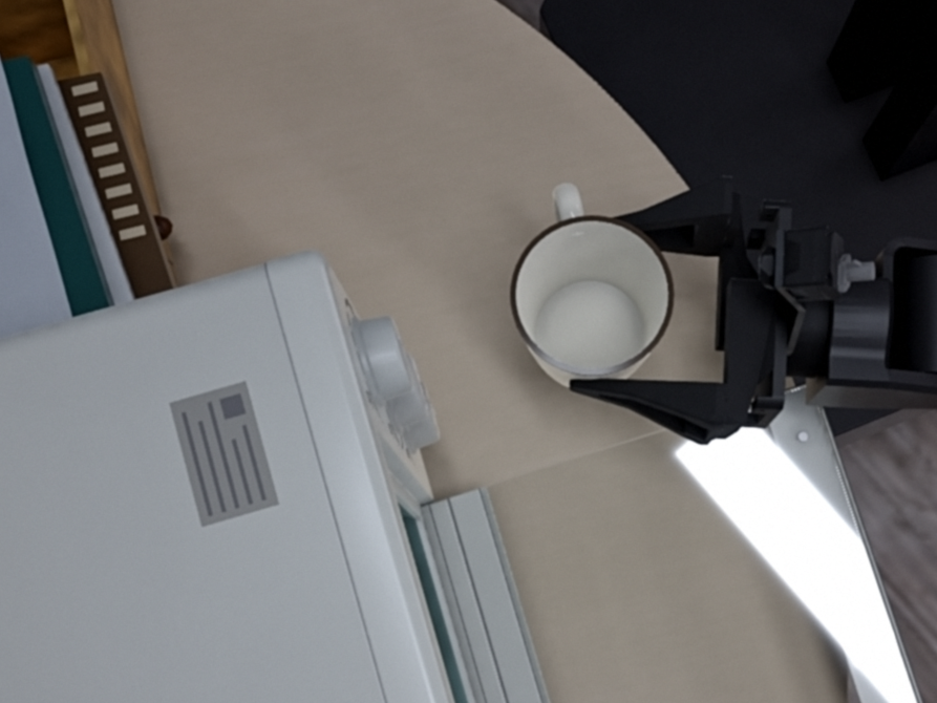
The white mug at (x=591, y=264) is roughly 7.8 centimeters across.
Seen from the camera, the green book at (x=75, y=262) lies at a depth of 61.0 centimeters.
